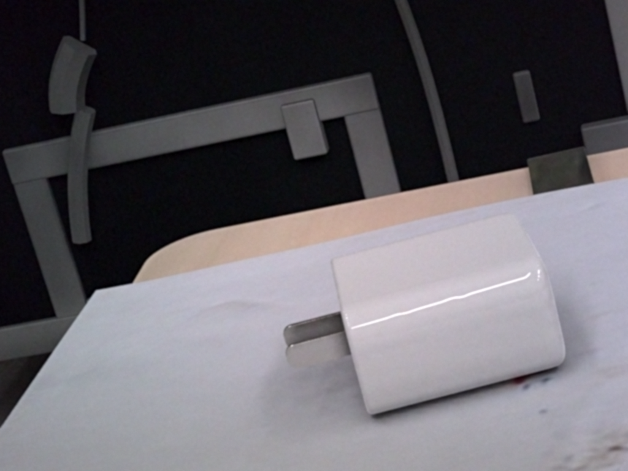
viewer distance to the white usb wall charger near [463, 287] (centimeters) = 41
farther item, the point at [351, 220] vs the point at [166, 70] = point at [166, 70]
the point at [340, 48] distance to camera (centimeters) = 188
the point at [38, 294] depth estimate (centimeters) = 203
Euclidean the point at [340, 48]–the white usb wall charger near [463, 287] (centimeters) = 148
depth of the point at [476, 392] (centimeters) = 42
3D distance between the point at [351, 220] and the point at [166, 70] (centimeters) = 132
